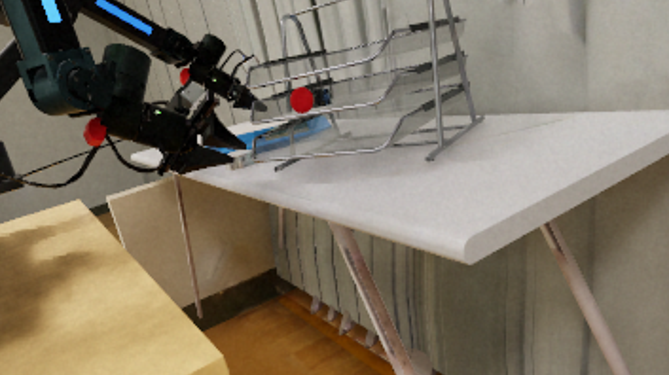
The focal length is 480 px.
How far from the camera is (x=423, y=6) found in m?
0.965

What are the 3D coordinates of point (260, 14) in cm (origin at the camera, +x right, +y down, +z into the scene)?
(-24.3, -55.7, 152.2)

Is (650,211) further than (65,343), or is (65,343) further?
(650,211)

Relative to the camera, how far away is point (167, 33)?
1043mm

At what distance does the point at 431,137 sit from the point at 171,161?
1.414 feet

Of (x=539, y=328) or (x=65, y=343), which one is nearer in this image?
(x=65, y=343)

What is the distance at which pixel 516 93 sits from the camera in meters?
0.859

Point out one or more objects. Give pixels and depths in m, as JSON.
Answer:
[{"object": "grey wire rack", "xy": [393, 93], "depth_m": 0.632}]

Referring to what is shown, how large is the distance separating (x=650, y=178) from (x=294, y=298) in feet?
4.644

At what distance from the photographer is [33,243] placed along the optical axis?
79.8cm

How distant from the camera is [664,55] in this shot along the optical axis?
0.660 meters

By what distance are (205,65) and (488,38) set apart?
62.4cm

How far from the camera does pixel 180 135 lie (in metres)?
0.638

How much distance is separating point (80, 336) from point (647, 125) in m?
0.684

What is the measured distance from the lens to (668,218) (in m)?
0.718

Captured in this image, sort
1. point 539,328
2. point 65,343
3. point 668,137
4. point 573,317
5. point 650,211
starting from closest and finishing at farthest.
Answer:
point 65,343 < point 668,137 < point 650,211 < point 573,317 < point 539,328

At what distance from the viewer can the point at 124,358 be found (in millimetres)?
375

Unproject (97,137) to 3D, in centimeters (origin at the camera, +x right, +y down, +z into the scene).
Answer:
(-29.8, -6.3, 57.9)
